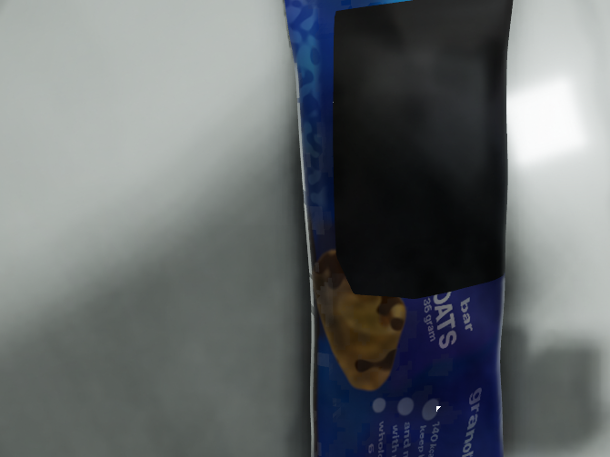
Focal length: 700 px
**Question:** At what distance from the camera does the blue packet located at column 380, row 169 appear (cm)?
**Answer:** Approximately 15 centimeters

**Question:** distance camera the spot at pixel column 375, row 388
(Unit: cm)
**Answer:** Approximately 16 centimeters

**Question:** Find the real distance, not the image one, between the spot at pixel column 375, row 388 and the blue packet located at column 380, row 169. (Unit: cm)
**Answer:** Approximately 5 centimeters

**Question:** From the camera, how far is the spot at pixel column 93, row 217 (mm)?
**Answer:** Approximately 176 millimeters

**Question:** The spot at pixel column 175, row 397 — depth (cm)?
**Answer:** Approximately 18 centimeters

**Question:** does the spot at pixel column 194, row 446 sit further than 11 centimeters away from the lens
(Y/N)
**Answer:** Y

